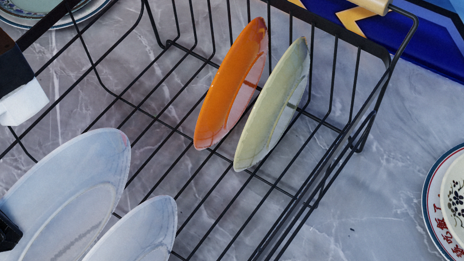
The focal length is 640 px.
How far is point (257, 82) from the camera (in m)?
0.700
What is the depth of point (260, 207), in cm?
68.0
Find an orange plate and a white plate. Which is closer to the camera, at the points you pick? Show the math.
Orange plate: at (247, 66), depth ≈ 61.7 cm
White plate: at (73, 199), depth ≈ 46.2 cm
Depths: 46.2 < 61.7
Closer to the camera: white plate
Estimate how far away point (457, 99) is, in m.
0.762
